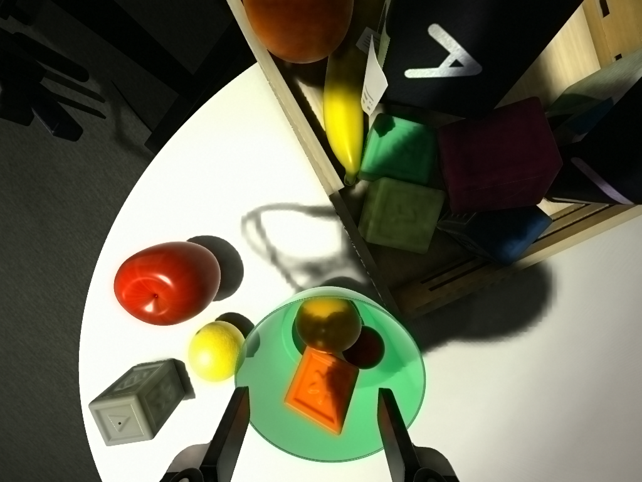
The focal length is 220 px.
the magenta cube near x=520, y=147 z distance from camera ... 129 mm
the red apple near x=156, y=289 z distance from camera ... 176 mm
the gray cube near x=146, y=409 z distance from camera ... 221 mm
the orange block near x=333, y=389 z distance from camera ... 183 mm
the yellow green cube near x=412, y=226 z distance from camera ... 176 mm
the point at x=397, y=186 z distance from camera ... 169 mm
